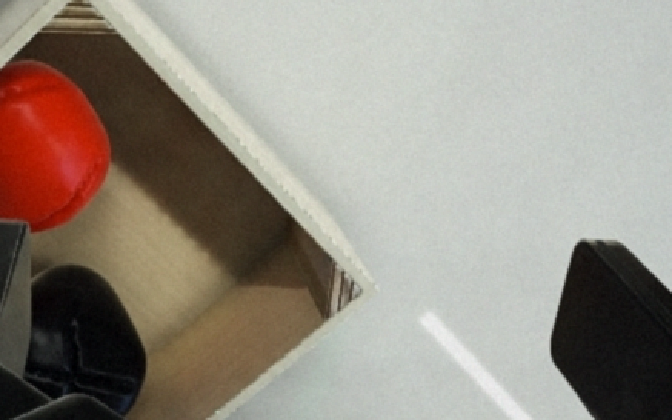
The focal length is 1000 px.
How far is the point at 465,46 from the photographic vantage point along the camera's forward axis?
355 mm

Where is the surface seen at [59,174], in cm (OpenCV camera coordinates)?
(-7.7, -1.0, 27.1)

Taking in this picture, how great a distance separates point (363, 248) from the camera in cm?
37.5

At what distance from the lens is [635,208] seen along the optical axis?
39.8 centimetres

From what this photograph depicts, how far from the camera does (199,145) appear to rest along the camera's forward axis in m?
0.339

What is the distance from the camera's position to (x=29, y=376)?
29.5 cm

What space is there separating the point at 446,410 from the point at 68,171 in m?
0.207

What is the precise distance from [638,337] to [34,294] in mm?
207

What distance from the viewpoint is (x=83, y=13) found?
25.4 cm

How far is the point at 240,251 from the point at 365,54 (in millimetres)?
81

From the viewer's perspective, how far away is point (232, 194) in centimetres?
34.9

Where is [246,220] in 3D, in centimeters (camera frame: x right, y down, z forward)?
(-3.2, 0.4, 35.4)

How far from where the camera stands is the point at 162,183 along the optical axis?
1.118 ft

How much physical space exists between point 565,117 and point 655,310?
0.781 ft

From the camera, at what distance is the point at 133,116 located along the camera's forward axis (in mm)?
329

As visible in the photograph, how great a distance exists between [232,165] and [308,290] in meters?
0.052

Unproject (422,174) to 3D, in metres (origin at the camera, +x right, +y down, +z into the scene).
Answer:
(0.030, -0.012, 0.369)
